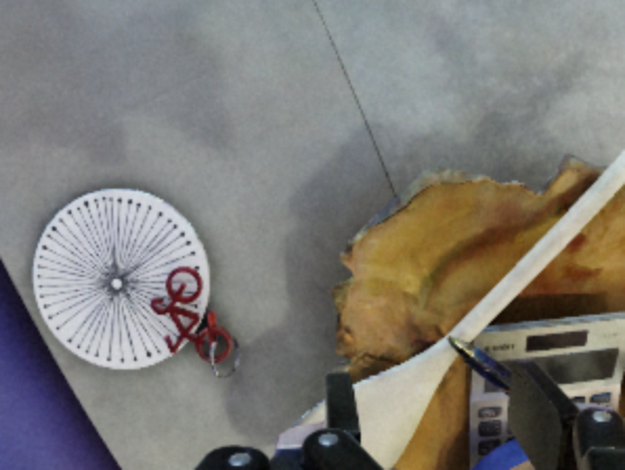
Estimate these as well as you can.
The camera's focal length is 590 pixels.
camera-to-dark pen seen at (468, 353) distance: 27.0 cm
camera range to the wooden spoon seen at (412, 387): 28.3 cm
the surface at (49, 166) z-depth: 30.8 cm
line length the surface at (386, 236) to the white coaster seen at (89, 250): 16.1 cm
depth reading for the white coaster seen at (89, 250): 30.9 cm
3D distance between the dark pen seen at (468, 353) and the surface at (19, 175): 26.2 cm
camera-to-surface at (386, 236) distance: 28.1 cm
